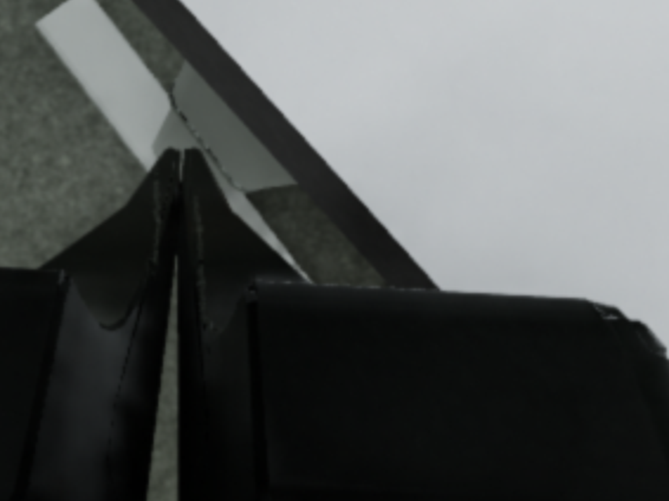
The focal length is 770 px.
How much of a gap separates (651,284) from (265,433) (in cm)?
8.0

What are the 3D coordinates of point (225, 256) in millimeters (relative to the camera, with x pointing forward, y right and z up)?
(93, -13, -1)

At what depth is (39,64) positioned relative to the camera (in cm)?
69.7

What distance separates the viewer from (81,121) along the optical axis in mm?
711

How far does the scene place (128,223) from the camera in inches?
3.97

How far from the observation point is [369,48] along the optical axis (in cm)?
9.1

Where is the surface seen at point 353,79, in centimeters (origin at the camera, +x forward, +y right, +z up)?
(9.1, 0.2, 2.0)

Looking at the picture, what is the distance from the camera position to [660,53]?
4.00 inches

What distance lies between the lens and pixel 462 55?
9.4 centimetres

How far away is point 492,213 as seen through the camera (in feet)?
0.316

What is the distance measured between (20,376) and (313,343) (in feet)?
0.043

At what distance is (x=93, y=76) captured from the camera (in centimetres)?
68.3

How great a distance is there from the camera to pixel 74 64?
2.222 feet

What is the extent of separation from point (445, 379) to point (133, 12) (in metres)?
0.750

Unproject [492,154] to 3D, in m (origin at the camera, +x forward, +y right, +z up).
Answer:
(0.096, 0.018, 0.012)
